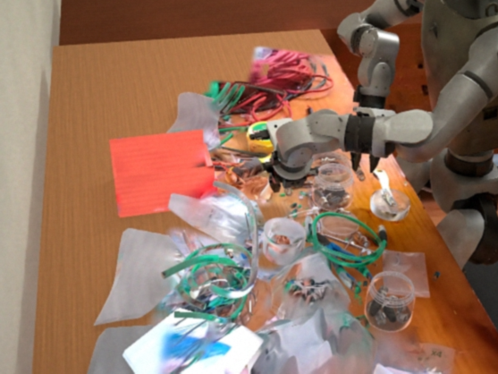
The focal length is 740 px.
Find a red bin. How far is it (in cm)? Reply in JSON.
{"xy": [176, 159], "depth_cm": 136.8}
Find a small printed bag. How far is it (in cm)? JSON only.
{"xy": [436, 360], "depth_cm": 104.3}
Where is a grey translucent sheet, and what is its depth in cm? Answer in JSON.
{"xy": [145, 248], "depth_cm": 119.0}
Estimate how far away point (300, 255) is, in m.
1.17
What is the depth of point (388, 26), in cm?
145.7
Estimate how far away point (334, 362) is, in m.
1.01
